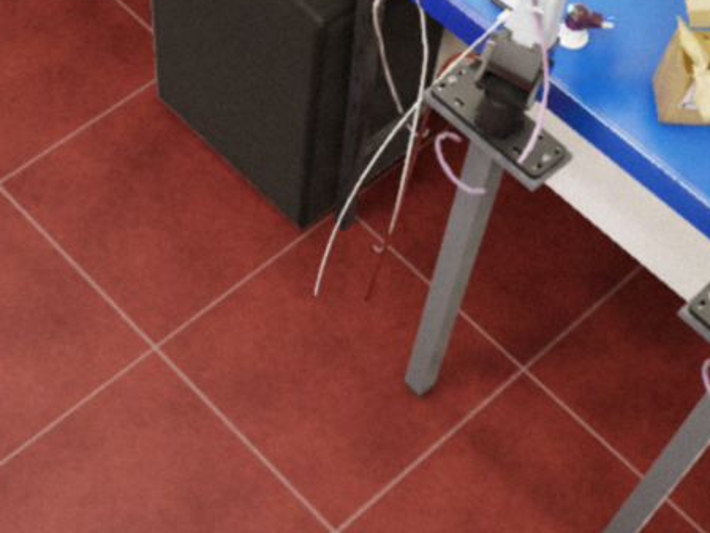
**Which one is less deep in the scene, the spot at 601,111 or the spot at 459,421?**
The spot at 601,111

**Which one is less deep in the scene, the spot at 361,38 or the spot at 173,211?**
The spot at 361,38

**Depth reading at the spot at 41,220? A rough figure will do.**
2.6 meters

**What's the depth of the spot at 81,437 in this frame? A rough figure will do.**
2.4 meters

